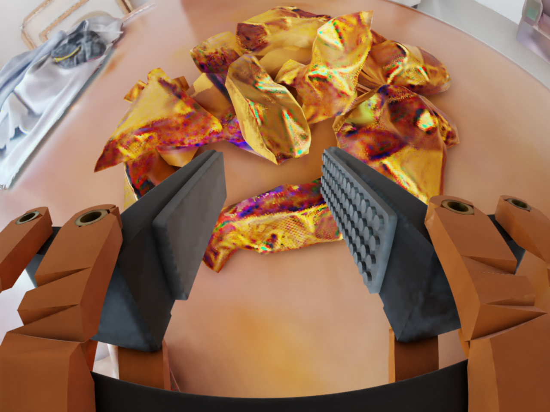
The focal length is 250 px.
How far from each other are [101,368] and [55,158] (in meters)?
0.29

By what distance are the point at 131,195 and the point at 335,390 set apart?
7.35 inches

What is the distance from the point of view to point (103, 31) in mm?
397

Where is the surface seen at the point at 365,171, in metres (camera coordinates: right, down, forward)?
(0.025, -0.010, 0.068)

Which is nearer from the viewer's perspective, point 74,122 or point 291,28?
point 291,28

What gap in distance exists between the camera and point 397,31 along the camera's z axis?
242 millimetres

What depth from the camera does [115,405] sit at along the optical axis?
0.01 m

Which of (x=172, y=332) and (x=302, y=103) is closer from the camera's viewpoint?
(x=172, y=332)

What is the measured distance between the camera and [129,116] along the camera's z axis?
0.447 ft

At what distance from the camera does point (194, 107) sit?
5.74 inches

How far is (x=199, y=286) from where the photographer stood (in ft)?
0.50

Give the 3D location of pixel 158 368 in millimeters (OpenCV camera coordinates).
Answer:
(-21, 30, 37)

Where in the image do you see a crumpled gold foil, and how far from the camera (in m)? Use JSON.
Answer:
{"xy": [277, 110], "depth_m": 0.136}

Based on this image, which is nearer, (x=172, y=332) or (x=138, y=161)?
(x=172, y=332)

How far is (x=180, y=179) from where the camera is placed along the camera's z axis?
0.210ft

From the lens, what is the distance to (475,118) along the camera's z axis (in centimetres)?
17.2

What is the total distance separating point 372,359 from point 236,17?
17.39 inches

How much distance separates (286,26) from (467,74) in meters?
0.20
